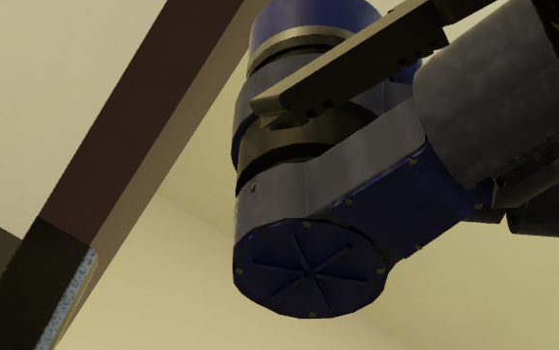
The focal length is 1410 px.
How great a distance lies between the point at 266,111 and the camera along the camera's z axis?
0.27 meters

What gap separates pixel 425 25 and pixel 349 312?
322 mm

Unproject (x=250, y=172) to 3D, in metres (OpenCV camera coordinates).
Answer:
(-0.012, -0.001, 0.585)

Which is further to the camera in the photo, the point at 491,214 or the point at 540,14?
the point at 491,214

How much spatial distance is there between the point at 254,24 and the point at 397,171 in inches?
6.16

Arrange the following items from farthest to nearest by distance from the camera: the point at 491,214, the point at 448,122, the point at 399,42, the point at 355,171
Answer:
1. the point at 491,214
2. the point at 355,171
3. the point at 448,122
4. the point at 399,42

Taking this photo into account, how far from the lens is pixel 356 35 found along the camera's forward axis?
0.933 feet

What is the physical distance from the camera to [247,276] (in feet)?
1.87

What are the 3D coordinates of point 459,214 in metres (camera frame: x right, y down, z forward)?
(0.069, 0.015, 0.535)

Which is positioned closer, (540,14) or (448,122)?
(540,14)

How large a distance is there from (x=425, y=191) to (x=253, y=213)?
2.84 inches

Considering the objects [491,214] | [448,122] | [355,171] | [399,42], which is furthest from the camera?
[491,214]

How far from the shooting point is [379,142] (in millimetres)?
533

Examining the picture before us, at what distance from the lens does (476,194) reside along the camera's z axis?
1.726ft

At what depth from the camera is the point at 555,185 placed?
586 mm

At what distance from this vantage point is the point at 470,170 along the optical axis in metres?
0.50

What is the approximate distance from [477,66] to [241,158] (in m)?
0.14

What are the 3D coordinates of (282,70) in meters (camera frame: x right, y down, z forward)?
(0.001, -0.044, 0.598)

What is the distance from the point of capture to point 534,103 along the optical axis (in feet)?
1.56

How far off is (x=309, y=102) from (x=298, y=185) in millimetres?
290

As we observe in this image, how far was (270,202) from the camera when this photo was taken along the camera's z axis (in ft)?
1.82

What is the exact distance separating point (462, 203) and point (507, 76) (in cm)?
6.8

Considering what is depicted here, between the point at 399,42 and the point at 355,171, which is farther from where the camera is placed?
the point at 355,171
